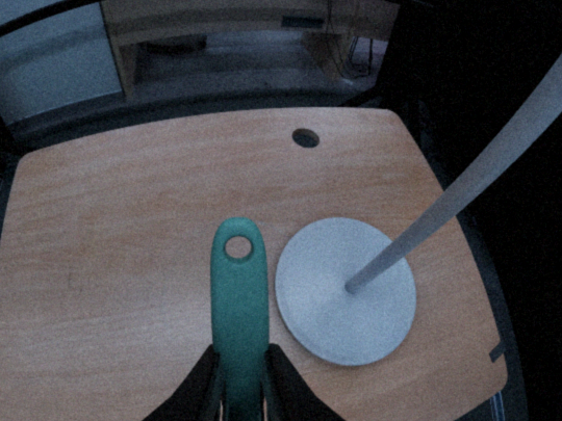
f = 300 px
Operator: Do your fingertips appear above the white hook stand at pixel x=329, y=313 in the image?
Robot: No.
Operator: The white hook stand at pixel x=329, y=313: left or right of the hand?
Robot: Right.
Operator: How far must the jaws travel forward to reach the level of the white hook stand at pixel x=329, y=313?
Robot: 222mm.
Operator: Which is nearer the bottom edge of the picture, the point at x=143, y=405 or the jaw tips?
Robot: The point at x=143, y=405.
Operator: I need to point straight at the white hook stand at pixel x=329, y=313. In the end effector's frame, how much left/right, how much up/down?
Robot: Right 111mm / down 151mm.
